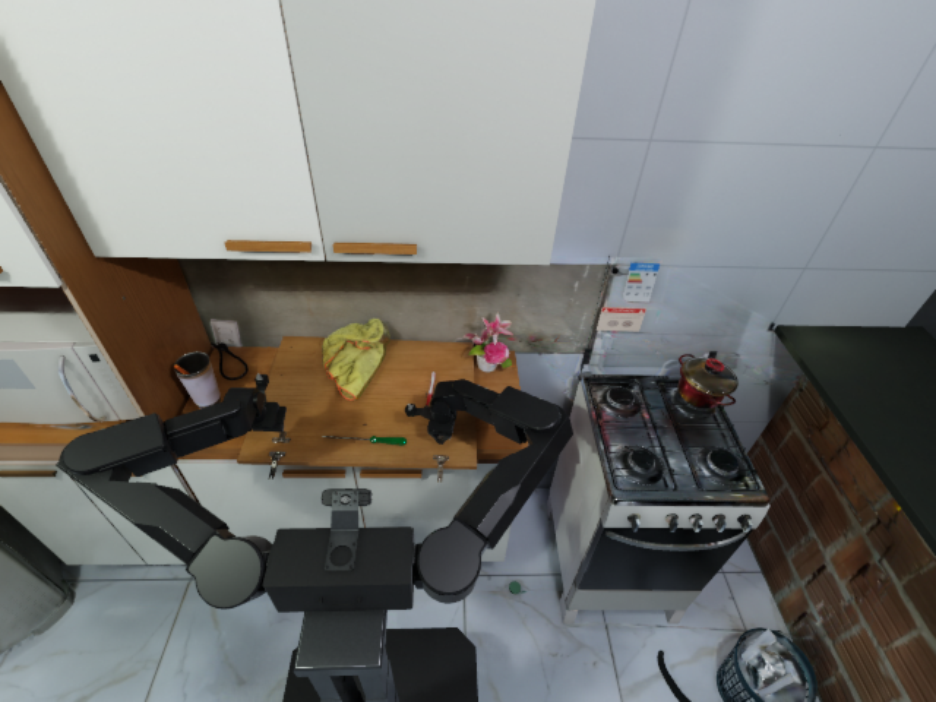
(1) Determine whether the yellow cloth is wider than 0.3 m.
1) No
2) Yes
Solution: 1
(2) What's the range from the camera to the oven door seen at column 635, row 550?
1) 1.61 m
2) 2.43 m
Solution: 1
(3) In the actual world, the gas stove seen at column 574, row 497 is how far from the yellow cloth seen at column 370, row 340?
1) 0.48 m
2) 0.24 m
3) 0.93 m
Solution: 3
